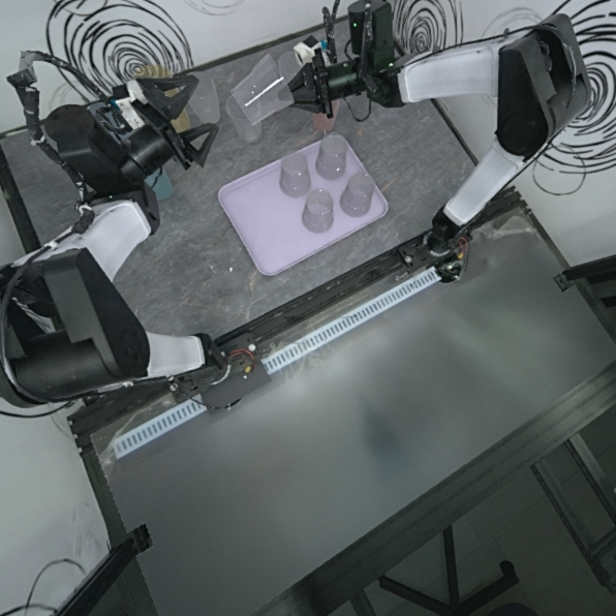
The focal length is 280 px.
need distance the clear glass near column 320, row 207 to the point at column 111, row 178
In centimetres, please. 38.6 cm
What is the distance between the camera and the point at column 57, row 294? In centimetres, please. 24.1 cm
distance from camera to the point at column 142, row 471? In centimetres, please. 64.3 cm
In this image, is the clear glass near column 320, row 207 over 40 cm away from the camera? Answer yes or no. yes
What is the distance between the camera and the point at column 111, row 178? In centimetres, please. 40.0 cm
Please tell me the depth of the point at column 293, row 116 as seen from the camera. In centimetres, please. 76.0 cm
